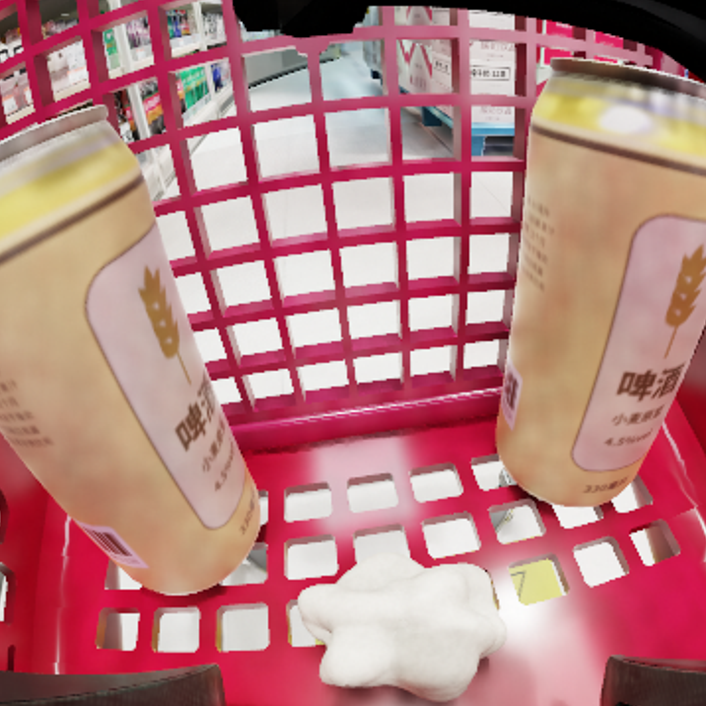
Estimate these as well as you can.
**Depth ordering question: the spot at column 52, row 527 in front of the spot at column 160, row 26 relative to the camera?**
Nope.

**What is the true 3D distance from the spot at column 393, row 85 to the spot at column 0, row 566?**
I'd say 22.1 cm.

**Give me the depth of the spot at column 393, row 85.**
12.0 cm or so.

